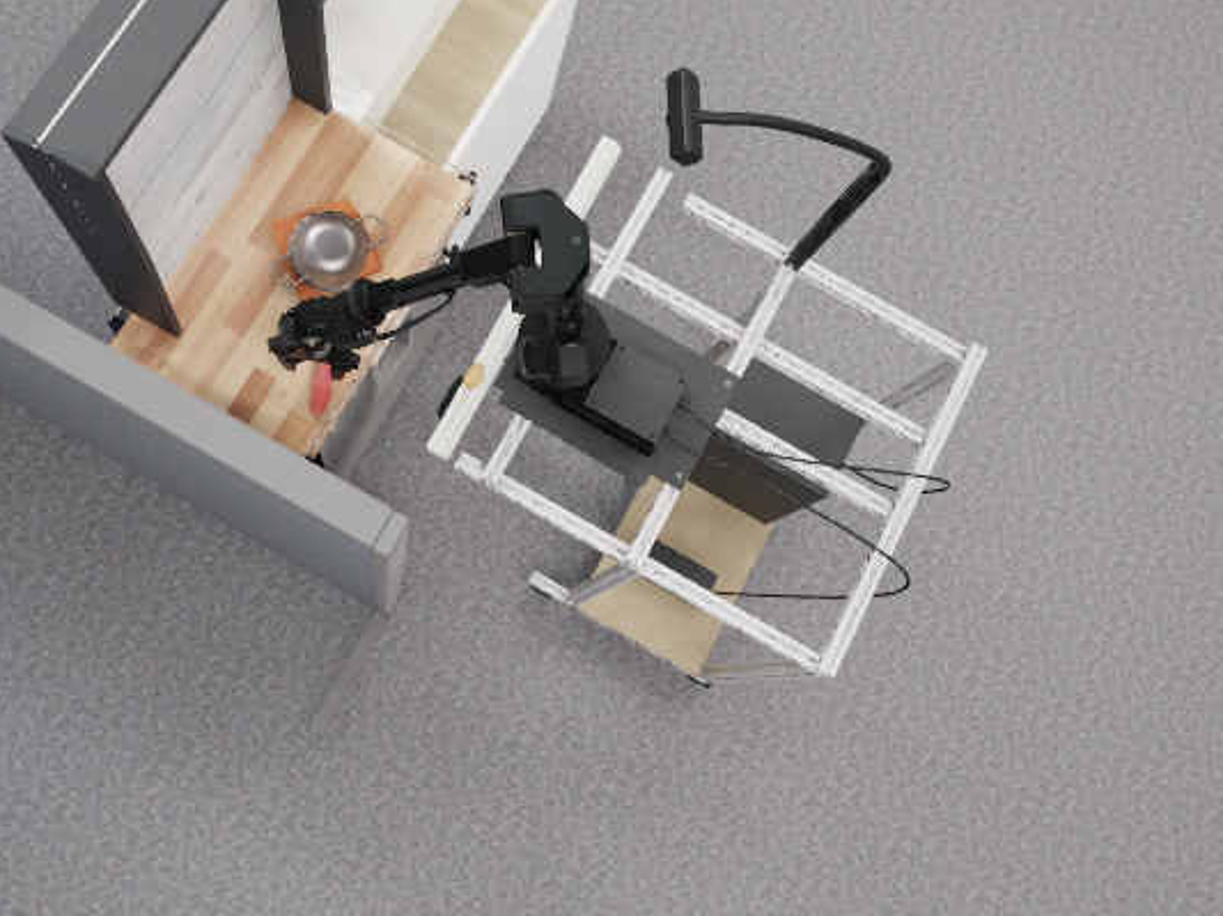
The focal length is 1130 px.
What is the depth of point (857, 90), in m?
2.157
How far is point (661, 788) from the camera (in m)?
1.853
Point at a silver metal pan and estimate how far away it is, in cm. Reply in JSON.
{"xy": [333, 251], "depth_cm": 131.8}
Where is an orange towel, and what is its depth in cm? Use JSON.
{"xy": [281, 230], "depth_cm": 135.4}
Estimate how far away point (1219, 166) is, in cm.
219.3
